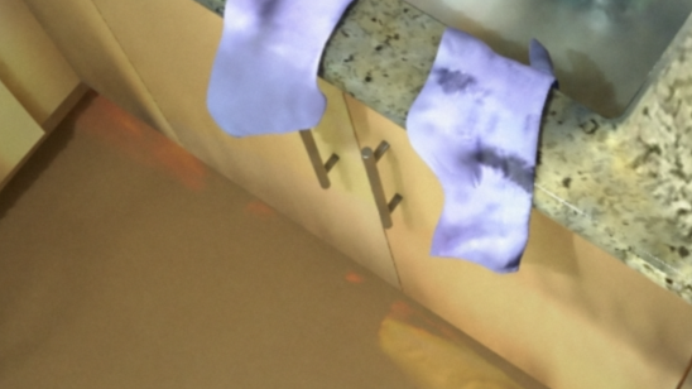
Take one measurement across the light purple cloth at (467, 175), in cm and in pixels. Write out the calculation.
Actual size ≈ 17.9 cm
Opposite edges: (451, 257), (493, 50)
Apparent size = √((493 - 451)² + (257 - 50)²) = 211 px
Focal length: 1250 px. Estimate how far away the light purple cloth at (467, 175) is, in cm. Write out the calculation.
Depth = focal length · actual size / apparent size = 1250 · 17.9 / 211 = 106.0 cm
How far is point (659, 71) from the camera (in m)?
1.050
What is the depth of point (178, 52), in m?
1.424
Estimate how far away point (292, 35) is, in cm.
107.0
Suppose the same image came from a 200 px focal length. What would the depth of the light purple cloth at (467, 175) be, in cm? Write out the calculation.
Depth = focal length · actual size / apparent size = 200 · 17.9 / 211 = 17.0 cm
